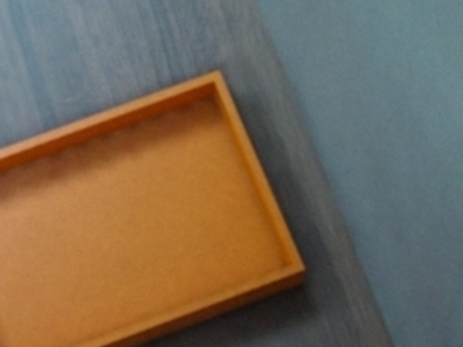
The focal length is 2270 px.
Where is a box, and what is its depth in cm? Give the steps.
Pixel: (45, 248)
Endpoints: (66, 125), (147, 340)
Size in pixels = √((147 - 66)² + (340 - 125)²) = 230 px
Physical size ≈ 21.4 cm
Depth = focal length · physical size / size in pixels = 2270 · 21.4 / 230 = 211.2 cm
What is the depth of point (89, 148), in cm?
211.0
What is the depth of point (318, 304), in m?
2.065
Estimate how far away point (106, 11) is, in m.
2.165
